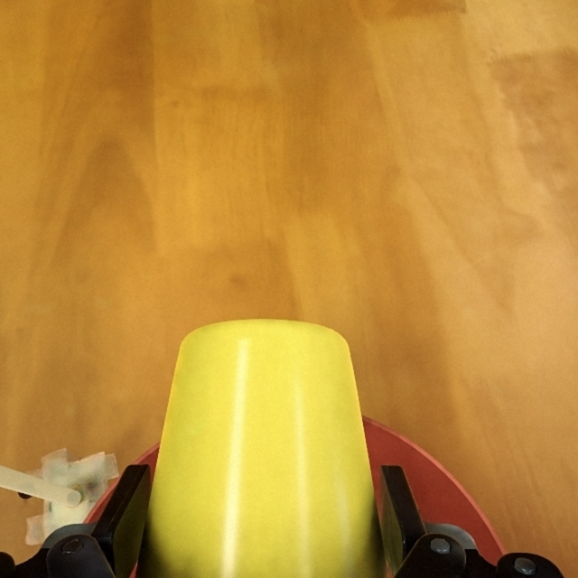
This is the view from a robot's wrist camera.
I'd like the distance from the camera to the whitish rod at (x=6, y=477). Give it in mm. 221 mm.
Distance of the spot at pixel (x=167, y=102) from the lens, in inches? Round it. 15 in.
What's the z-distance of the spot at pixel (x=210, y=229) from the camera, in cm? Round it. 34 cm.
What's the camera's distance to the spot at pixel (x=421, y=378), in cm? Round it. 29 cm.
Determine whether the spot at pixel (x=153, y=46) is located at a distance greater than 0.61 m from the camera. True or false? False.
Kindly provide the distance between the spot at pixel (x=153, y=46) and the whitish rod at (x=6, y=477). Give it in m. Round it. 0.31 m.
